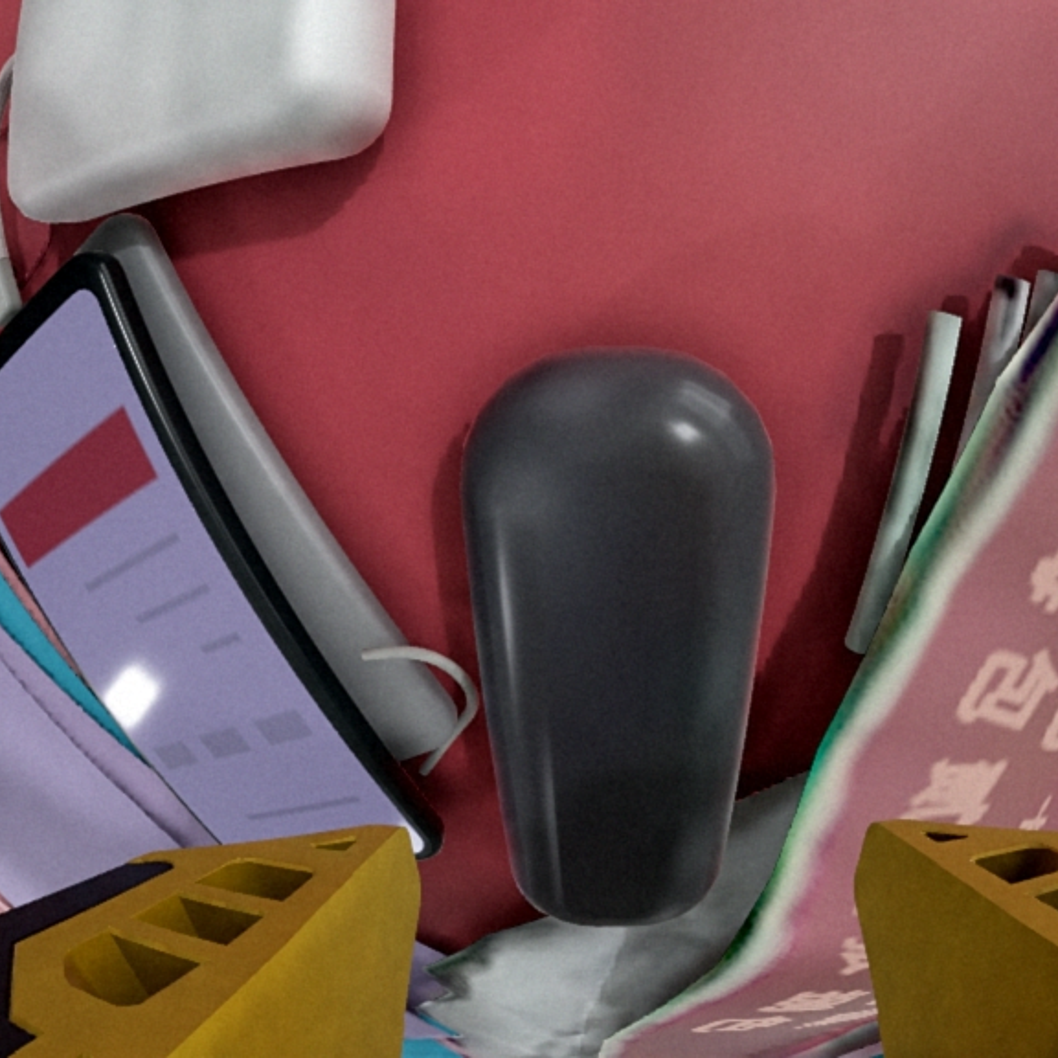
Prompt: Can you tell whether the black glasses case is broader than 29 mm? Answer yes or no.
Response: yes

Prompt: At what distance from the camera does the black phone at column 158, row 555 appear?
Response: approx. 108 mm

